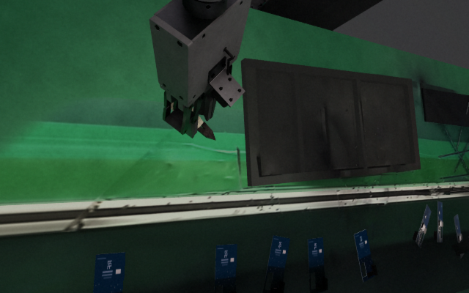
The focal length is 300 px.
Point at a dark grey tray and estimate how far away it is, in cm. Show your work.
Position in the image: (348, 131)
Edge pixels: (328, 68), (334, 177)
Apparent size = √((334 - 328)² + (177 - 68)²) = 109 px
Actual size ≈ 22.0 cm
Distance from the camera = focal length × actual size / apparent size = 300 × 22.0 / 109 = 60.6 cm
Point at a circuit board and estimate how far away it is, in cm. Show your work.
Position in the image: (417, 235)
Edge pixels: (416, 243), (428, 205)
Apparent size = √((428 - 416)² + (243 - 205)²) = 40 px
Actual size ≈ 9.9 cm
Distance from the camera = focal length × actual size / apparent size = 300 × 9.9 / 40 = 74.2 cm
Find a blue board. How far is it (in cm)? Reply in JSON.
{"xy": [316, 252], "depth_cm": 55.1}
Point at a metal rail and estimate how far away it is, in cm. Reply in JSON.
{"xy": [164, 214], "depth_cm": 43.4}
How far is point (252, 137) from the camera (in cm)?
50.0
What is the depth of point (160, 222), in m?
0.431
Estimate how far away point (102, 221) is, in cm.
39.6
